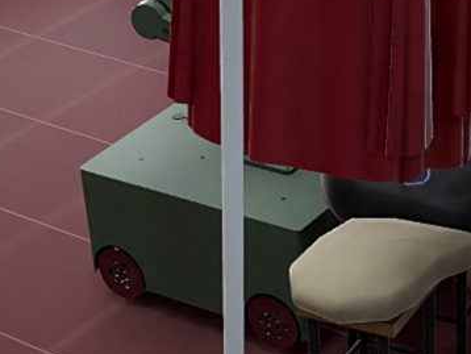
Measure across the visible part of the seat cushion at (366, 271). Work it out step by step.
Actual span ≈ 31.6 cm
Edge pixels: (289, 271), (463, 271)
Apparent span = 463 − 289 = 174 px
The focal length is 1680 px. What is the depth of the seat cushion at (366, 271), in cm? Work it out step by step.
Depth = focal length × actual span / apparent span = 1680 × 31.6 / 174 = 305.1 cm
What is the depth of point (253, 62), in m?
2.248
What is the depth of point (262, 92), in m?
2.252
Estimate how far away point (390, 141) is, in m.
2.184
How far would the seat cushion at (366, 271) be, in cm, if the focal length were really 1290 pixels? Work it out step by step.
Depth = focal length × actual span / apparent span = 1290 × 31.6 / 174 = 234.3 cm
